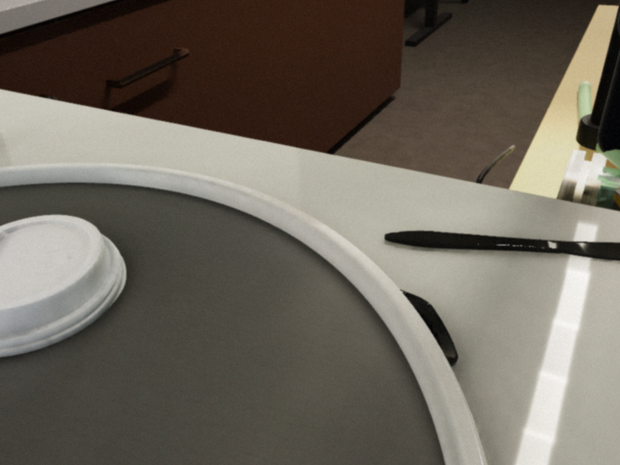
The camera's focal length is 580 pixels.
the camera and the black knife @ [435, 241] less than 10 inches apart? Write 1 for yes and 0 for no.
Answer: 0
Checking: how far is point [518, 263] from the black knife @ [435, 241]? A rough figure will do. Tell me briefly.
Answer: About 2 inches, straight-line.
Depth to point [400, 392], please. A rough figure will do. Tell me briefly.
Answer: Its depth is about 9 inches.
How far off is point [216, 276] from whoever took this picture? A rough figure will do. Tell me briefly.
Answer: 11 inches or so.
